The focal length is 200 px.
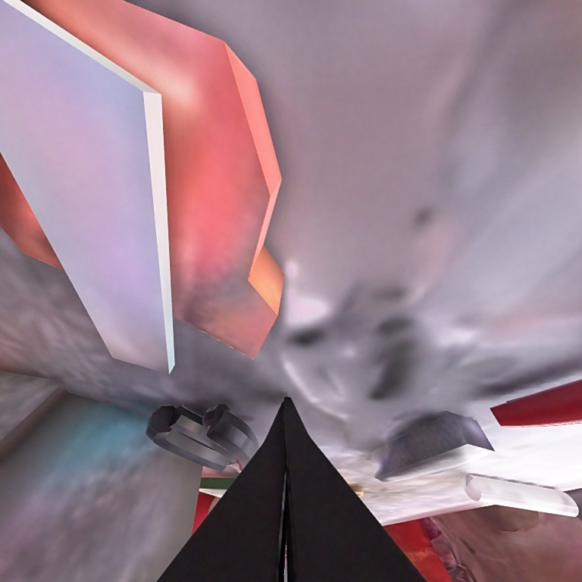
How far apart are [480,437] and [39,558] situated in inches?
7.27

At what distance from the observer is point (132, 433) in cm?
11.7

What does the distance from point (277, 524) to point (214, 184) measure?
6.3 centimetres

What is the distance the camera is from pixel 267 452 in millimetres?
61

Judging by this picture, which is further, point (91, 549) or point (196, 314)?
point (91, 549)

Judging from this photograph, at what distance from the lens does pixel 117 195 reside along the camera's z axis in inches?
1.05

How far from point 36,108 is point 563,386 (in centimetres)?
14.8

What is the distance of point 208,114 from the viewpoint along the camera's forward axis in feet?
0.08

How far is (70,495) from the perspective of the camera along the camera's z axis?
3.51 inches

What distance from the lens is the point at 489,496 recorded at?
0.14 m

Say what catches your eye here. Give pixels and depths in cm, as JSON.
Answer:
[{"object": "white tube", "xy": [503, 494], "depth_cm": 14.3}, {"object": "small grey block", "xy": [436, 443], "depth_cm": 10.0}, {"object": "scissors", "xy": [234, 438], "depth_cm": 9.4}]

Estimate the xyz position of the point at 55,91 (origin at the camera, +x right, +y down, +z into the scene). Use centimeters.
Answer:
(-2.4, -2.0, 2.0)

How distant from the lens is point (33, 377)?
103 mm

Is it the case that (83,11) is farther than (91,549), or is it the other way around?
(91,549)

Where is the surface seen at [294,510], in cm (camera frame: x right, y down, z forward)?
(0.1, 4.3, 4.0)

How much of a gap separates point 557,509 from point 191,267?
0.941 ft

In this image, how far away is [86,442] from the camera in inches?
3.99

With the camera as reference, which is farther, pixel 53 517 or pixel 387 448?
pixel 387 448
